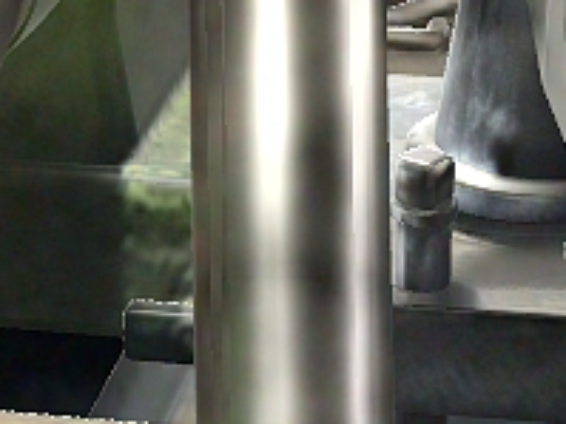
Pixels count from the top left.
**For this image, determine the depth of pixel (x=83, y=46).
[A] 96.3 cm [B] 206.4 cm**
A

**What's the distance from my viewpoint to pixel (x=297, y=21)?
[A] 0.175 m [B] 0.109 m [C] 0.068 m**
B

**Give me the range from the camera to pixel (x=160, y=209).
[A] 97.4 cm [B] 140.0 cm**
A

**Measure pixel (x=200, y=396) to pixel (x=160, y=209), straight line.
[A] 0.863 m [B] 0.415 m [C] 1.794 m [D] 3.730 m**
A

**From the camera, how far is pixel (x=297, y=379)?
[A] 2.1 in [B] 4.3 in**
B

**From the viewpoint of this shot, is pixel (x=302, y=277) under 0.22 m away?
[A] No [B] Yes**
B

